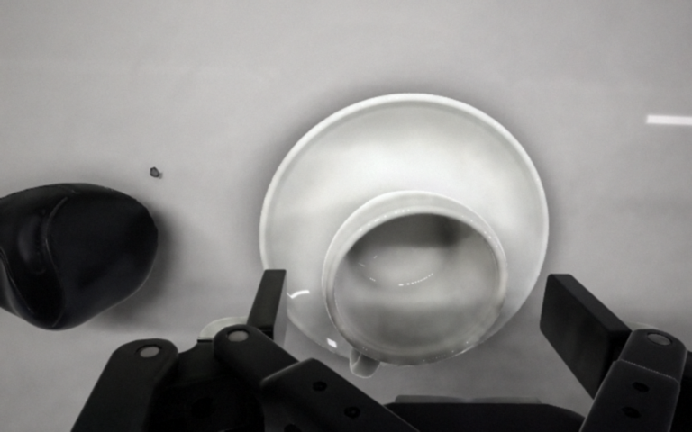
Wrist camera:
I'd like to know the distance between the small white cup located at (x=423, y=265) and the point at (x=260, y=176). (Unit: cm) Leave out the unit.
8.0

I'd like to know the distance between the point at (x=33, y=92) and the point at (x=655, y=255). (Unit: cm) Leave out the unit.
28.2

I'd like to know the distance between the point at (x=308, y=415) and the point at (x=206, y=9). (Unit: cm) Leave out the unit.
16.1

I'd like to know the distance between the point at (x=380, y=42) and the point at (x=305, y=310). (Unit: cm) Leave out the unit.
11.8

